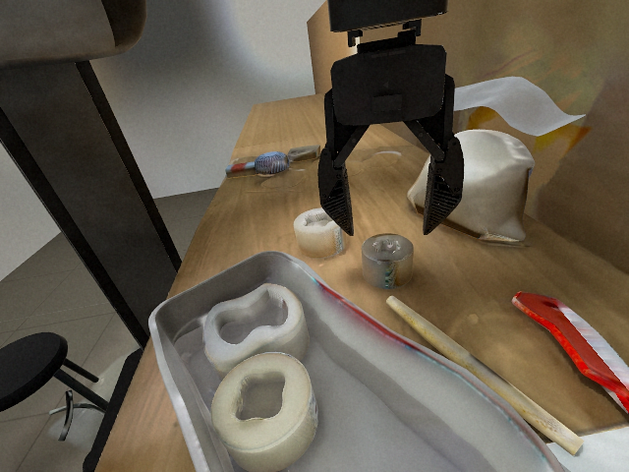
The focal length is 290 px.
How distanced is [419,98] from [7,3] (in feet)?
1.04

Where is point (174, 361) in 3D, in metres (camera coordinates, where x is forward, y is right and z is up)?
(0.215, -0.102, -0.091)

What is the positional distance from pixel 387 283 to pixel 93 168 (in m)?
0.49

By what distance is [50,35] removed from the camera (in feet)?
0.81

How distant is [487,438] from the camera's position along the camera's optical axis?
146 millimetres

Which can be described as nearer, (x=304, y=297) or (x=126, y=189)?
(x=304, y=297)

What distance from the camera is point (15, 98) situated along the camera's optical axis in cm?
39.4

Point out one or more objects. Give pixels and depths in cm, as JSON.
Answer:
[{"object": "cream silicone mold", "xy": [292, 396], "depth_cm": 18.6}, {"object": "cream stick", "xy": [570, 444], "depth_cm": 17.4}, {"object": "small grey block", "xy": [298, 156], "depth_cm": 73.1}]

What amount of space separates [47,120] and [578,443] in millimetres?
657

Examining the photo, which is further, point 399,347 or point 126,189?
point 126,189

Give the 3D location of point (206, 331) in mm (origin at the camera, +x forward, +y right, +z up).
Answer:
(241, -88, -78)

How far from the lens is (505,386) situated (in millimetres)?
204

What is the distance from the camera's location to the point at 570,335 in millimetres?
231

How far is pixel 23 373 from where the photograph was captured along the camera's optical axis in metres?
0.77

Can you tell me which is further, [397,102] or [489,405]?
[397,102]

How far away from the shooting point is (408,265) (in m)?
0.31

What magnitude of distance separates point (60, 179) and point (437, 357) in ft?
1.84

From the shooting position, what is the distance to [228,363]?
21.5 cm
